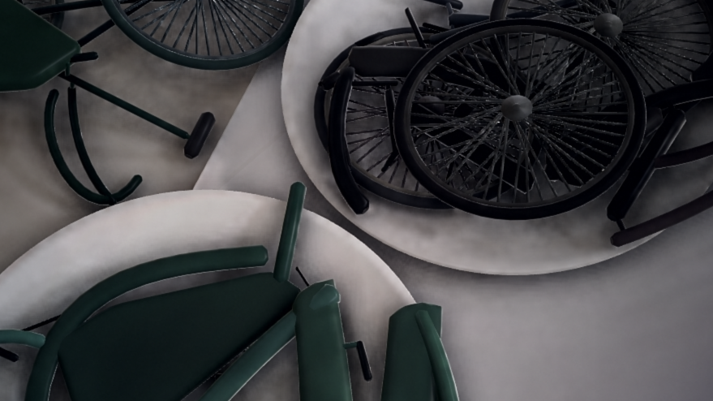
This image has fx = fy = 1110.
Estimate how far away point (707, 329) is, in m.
0.288
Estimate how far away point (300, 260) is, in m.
0.297
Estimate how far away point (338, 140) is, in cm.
30.4
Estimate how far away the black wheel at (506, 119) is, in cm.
29.4
